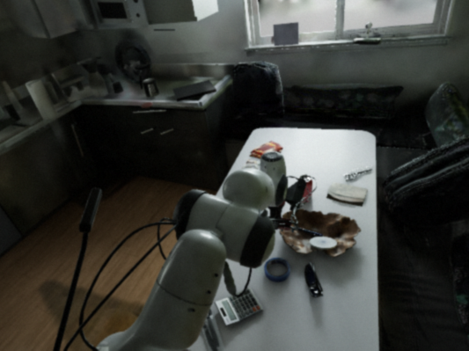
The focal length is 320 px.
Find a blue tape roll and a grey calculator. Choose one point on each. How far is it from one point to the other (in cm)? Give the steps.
Blue tape roll: at (287, 274), depth ≈ 116.2 cm
Grey calculator: at (239, 312), depth ≈ 107.4 cm
Gap across the image ≈ 20.7 cm
Depth gap = 116.2 − 107.4 = 8.8 cm
Straight-line distance = √(gap across the image² + depth gap²) = √(20.7² + 8.8²) = 22.5 cm
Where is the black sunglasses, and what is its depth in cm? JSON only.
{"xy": [311, 270], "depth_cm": 116.5}
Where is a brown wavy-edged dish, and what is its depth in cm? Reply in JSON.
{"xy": [342, 224], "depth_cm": 129.4}
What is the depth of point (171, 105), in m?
2.380
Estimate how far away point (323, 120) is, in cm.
257.7
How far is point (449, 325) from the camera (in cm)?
115.9
